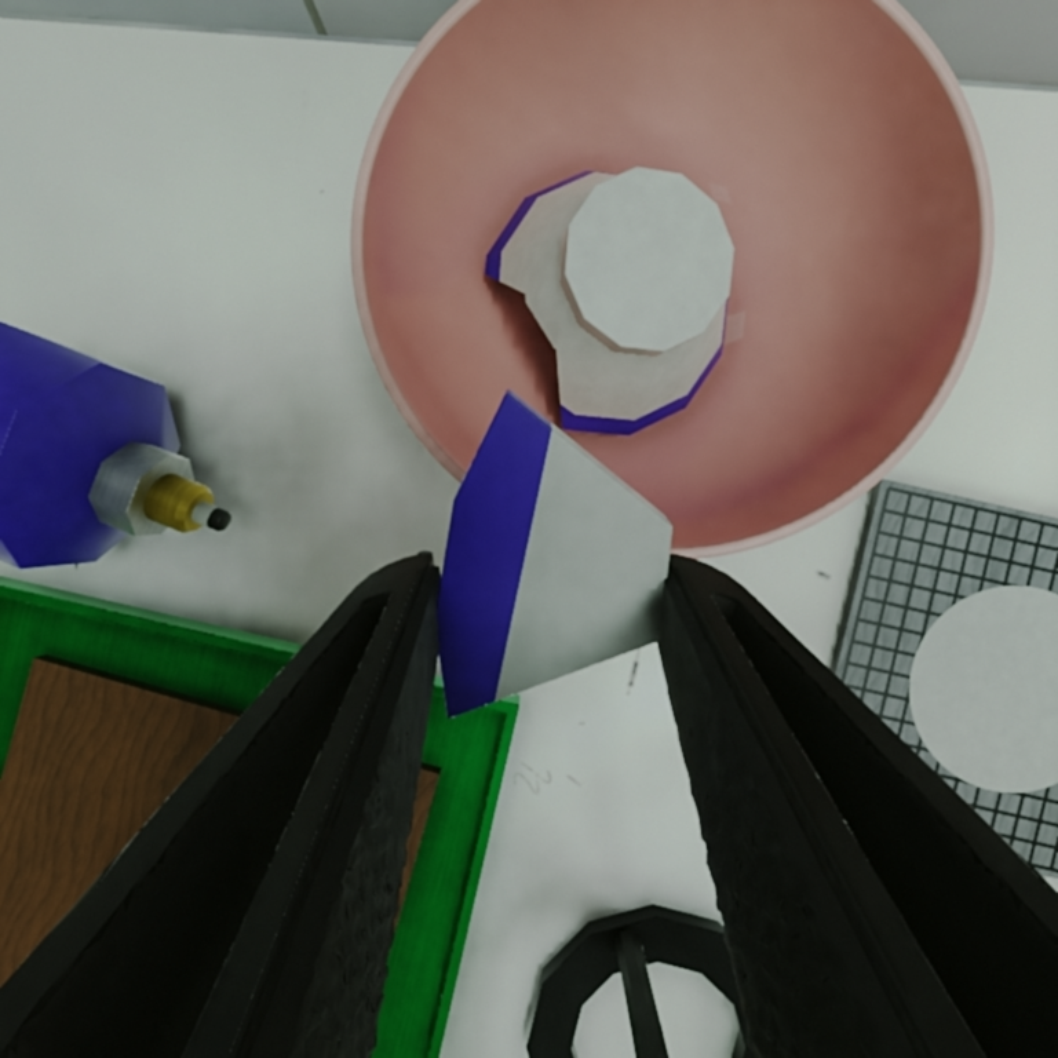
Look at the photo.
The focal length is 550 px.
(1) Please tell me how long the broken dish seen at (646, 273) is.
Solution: 77mm.
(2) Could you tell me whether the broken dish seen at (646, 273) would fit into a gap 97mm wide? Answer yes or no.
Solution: Yes.
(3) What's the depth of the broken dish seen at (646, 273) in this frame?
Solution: 140mm.
